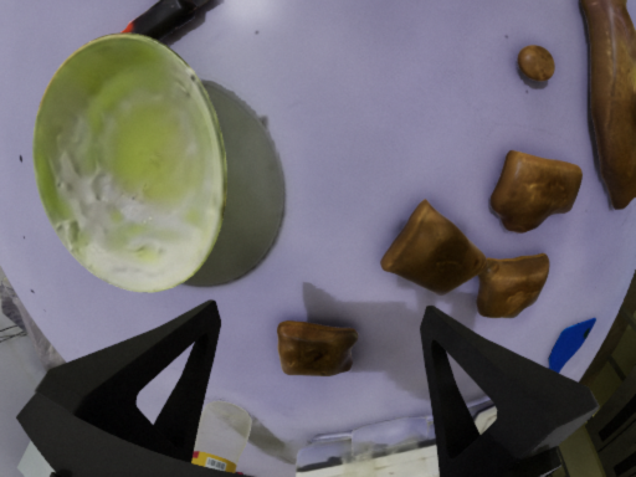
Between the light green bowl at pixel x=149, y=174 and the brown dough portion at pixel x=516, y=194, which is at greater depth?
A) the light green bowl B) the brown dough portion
A
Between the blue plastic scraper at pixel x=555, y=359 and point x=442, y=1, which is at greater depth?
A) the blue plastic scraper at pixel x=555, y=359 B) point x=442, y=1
A
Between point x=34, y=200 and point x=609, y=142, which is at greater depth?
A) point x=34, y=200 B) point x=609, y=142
A
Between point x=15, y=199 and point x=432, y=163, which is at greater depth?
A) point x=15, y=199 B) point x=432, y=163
A
